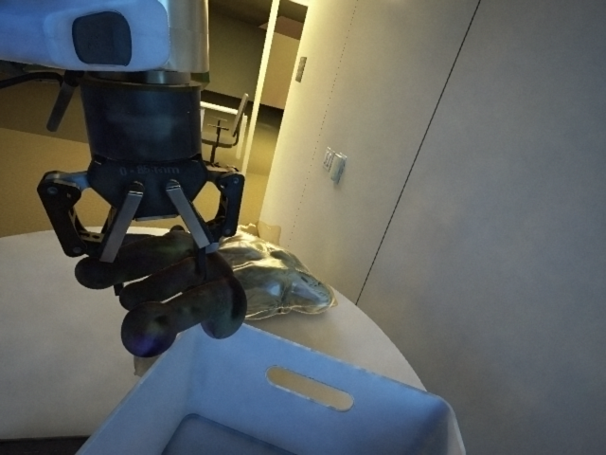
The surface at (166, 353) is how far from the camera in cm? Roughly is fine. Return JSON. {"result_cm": 31}
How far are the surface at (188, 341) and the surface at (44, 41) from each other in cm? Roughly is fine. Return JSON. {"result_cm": 30}
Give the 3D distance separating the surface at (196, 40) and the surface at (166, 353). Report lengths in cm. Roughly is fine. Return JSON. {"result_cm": 27}
